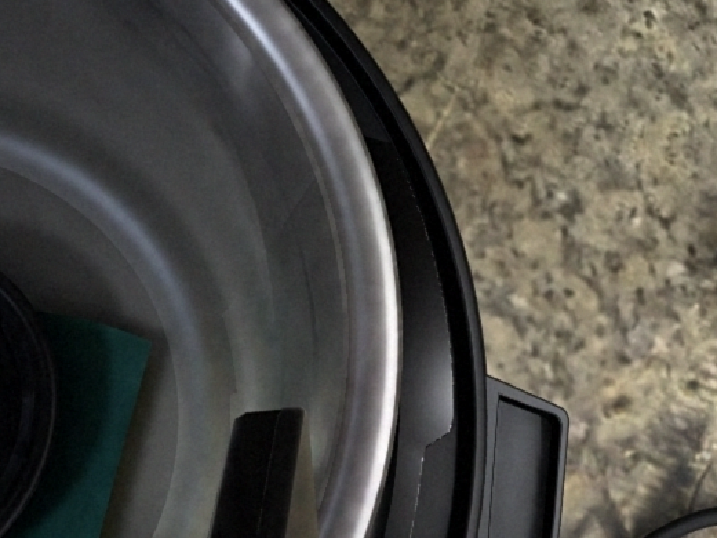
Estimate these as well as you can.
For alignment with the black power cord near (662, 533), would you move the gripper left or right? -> From what I can see, right.
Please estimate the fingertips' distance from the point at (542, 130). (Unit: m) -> About 0.361 meters.
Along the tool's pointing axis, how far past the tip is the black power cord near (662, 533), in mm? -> Something like 232 millimeters.
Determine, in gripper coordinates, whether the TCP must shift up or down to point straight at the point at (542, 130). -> In the end effector's frame, pointing straight at the point at (542, 130) requires the gripper to move down.
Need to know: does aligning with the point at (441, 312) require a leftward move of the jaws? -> yes
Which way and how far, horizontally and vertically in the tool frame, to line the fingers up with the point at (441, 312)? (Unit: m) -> The sideways and vertical offset from the gripper's axis to the point at (441, 312) is 0.022 meters to the left and 0.049 meters down.
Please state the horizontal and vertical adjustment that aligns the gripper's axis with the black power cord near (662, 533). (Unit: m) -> The gripper should go 0.046 meters to the right and 0.239 meters down.
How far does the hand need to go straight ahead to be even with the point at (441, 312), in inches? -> Estimated 3.8 inches.
